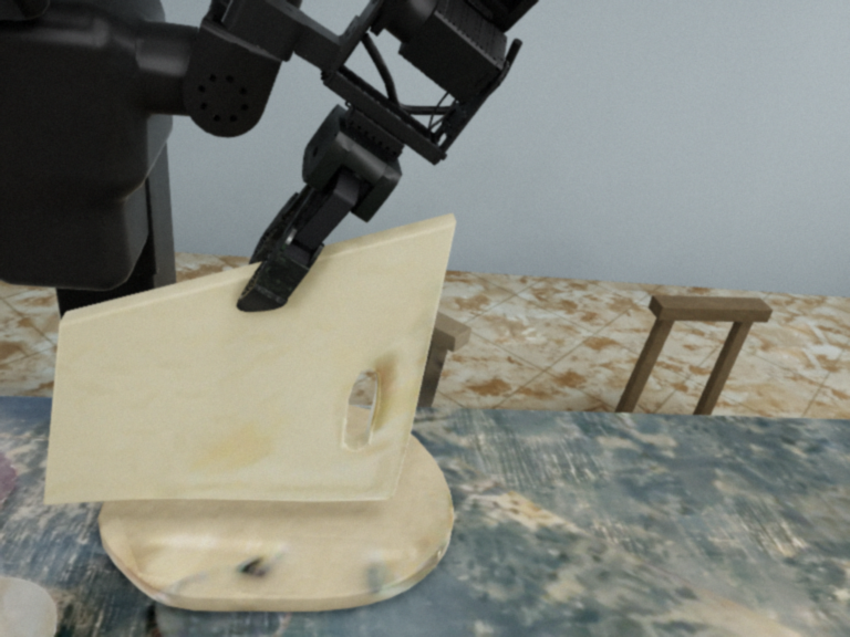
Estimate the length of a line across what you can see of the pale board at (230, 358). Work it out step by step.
Physical size ≈ 30.6 cm
Edge pixels: (56, 360), (427, 357)
Apparent size = sqrt((427 - 56)^2 + (360 - 357)^2) = 371 px
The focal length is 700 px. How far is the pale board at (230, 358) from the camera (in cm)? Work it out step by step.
Depth = focal length * physical size / apparent size = 700 * 30.6 / 371 = 57.7 cm
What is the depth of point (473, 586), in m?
0.696
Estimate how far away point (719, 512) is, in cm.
82.9
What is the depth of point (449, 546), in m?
0.735
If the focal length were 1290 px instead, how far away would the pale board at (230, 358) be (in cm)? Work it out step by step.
Depth = focal length * physical size / apparent size = 1290 * 30.6 / 371 = 106.4 cm
